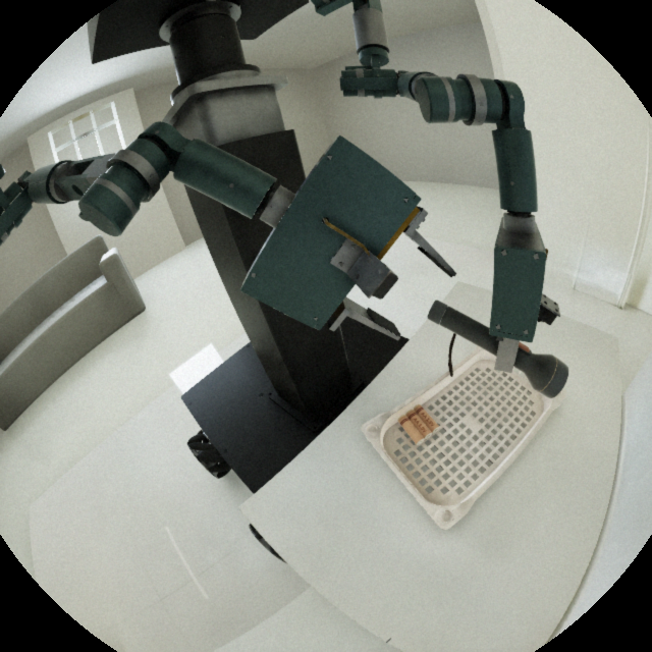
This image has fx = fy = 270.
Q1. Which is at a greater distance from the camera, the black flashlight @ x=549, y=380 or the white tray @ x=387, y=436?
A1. The white tray

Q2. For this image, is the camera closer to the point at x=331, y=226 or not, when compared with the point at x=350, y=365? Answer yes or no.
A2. Yes

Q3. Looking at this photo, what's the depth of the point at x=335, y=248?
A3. Roughly 20.8 centimeters

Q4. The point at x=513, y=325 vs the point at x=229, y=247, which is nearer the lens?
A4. The point at x=513, y=325

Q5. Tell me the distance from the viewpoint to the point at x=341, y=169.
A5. Roughly 17.4 centimeters

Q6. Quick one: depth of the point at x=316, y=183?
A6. Roughly 17.8 centimeters

